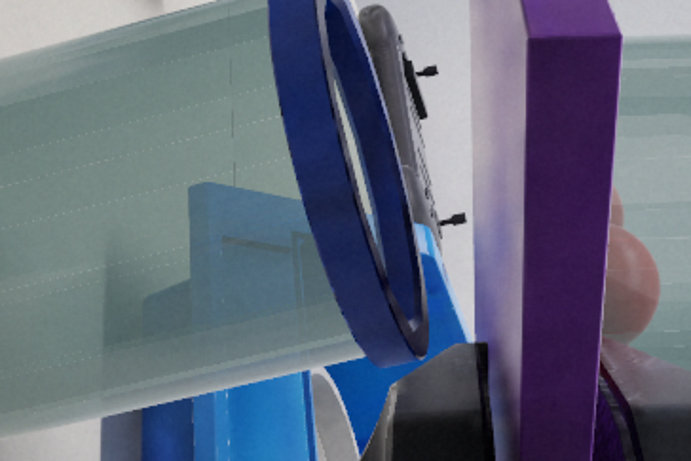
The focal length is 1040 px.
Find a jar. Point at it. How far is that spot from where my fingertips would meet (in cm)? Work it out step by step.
Where the fingertips would meet: pixel (531, 359), depth ≈ 10.9 cm
Jar: pixel (57, 192), depth ≈ 12.1 cm
Forward = object depth - fingertip depth = 12.1 - 10.9 = 1.2 cm
Right of the fingertips ≈ -5.4 cm
Down from the fingertips ≈ -1.9 cm
Total distance = √(forward² + right² + down²) = √(1.2² + (-5.4)² + (-1.9)²) = 5.8 cm
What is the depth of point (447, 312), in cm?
30.4
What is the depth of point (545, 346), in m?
0.065
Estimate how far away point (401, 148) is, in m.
0.763
